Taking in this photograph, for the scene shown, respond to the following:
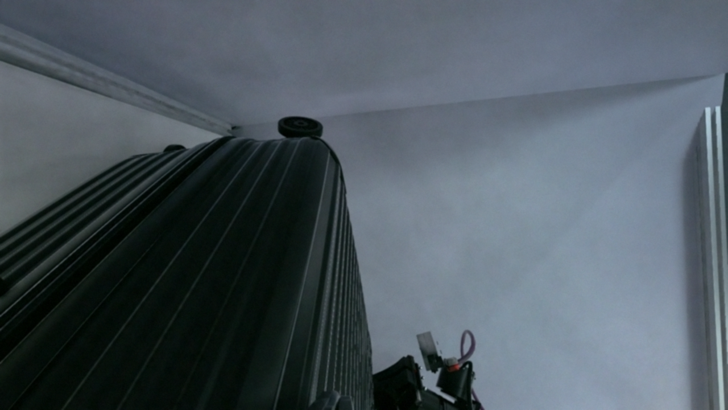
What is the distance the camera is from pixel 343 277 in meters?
0.25

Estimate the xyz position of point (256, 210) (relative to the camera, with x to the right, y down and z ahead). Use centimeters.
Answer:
(-6.4, 0.3, 17.9)

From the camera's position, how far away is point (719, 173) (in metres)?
0.58

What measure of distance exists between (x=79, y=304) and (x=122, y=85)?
0.33m

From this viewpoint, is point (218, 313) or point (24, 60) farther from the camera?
point (24, 60)

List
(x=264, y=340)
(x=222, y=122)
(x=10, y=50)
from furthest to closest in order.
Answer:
(x=222, y=122) > (x=10, y=50) > (x=264, y=340)

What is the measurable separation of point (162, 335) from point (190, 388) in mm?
28

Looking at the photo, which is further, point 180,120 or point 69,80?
point 180,120

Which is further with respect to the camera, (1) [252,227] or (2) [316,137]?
(2) [316,137]

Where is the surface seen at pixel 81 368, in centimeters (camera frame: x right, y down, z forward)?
(-9.7, 5.6, 10.2)

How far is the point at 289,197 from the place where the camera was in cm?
19.0

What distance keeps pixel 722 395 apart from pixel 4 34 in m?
1.18

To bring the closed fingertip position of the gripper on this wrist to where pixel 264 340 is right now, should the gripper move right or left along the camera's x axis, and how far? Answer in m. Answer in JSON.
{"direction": "left", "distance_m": 0.027}

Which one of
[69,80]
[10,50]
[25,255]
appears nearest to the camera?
[25,255]

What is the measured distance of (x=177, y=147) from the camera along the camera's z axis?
36.0cm

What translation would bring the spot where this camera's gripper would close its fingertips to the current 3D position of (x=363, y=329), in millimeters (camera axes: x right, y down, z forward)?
(10, 86, 254)

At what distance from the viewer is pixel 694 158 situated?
0.60m

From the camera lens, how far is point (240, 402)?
0.306 feet

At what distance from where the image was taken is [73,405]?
3.58 inches

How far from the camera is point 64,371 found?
101 millimetres

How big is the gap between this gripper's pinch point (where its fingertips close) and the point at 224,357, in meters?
0.04

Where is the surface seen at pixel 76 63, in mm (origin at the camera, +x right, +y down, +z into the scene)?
(-277, -136, 288)

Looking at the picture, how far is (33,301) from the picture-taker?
0.382ft

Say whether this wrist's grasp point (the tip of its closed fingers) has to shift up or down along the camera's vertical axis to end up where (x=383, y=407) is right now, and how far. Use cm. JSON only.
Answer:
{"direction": "down", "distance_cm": 25.6}

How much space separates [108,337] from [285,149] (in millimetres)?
177

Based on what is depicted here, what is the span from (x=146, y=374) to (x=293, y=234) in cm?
8.2

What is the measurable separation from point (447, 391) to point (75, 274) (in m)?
0.54
